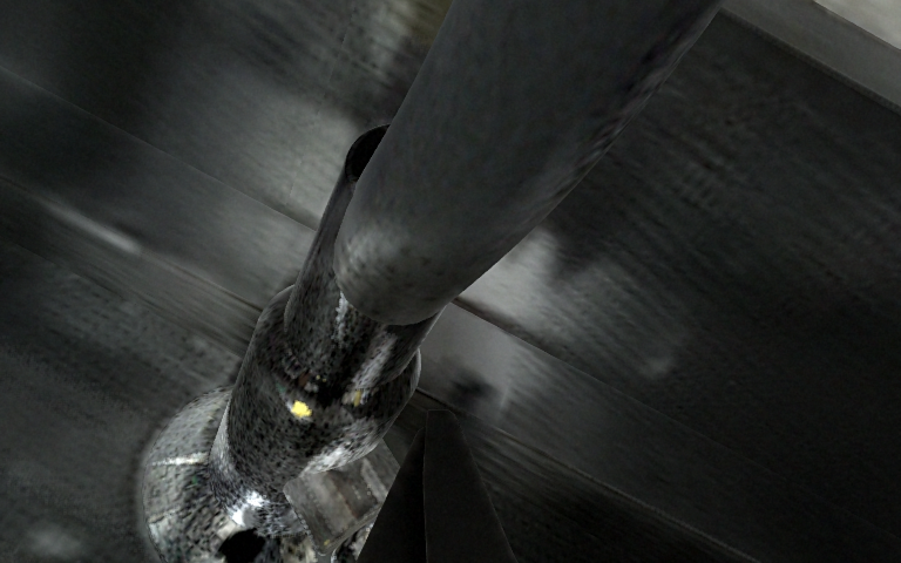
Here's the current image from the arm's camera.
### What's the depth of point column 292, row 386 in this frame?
12.8 cm.

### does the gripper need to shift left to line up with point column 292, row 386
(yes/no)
Yes.

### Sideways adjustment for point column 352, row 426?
Left 1.3 cm.

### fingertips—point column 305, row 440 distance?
3.3 cm.

